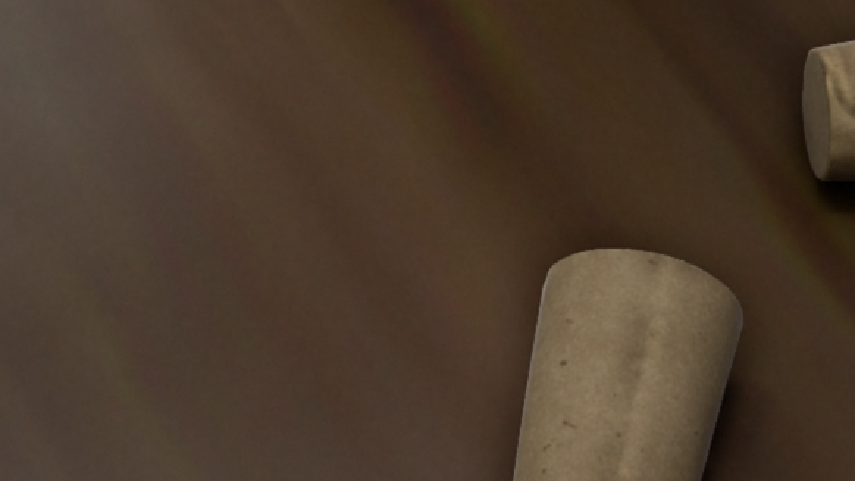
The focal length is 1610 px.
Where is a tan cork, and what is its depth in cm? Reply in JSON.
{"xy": [598, 355], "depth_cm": 15.5}
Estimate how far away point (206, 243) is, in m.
0.18
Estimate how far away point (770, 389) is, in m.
0.17
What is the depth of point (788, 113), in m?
0.20
